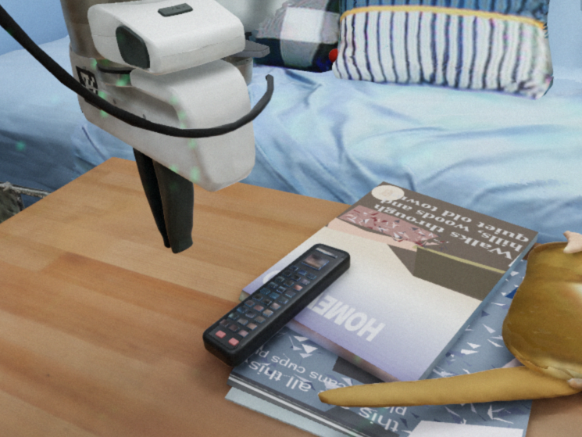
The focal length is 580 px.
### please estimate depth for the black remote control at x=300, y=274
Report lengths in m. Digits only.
0.565

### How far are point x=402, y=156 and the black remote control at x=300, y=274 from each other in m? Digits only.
0.451

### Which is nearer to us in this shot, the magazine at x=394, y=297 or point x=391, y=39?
magazine at x=394, y=297

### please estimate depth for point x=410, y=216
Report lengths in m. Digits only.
0.669

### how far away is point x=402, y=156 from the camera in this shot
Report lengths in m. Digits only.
0.951

